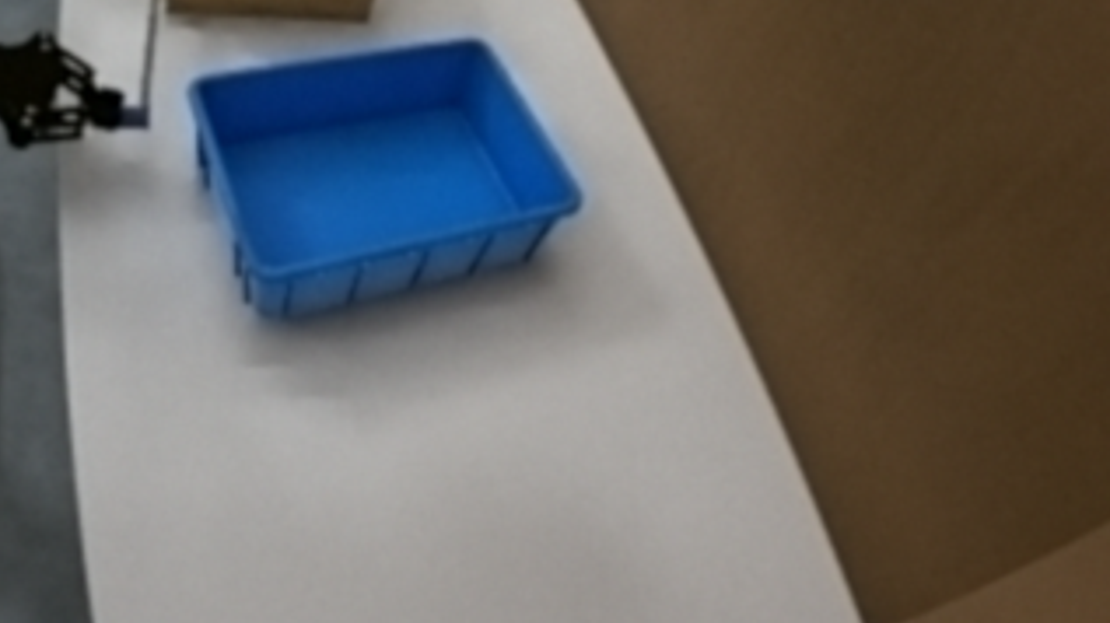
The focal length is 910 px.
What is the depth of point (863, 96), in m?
0.536
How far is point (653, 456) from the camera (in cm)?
59.5
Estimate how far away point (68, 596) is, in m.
0.989
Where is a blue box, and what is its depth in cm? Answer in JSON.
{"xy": [435, 138], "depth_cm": 72.3}
